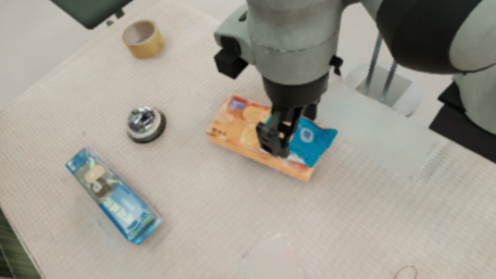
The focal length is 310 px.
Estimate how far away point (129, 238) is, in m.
0.489
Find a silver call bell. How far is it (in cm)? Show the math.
Pixel: (152, 121)
Opposite edges: (127, 123), (165, 127)
Size in the image = sqrt((165 - 127)^2 + (127 - 123)^2) = 38 px
Actual size ≈ 7.5 cm
Depth = focal length * actual size / size in the image = 310 * 7.5 / 38 = 61.2 cm
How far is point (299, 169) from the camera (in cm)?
50.5
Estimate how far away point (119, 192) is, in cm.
53.0
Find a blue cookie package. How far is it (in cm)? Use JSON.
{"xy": [139, 212], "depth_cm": 50.6}
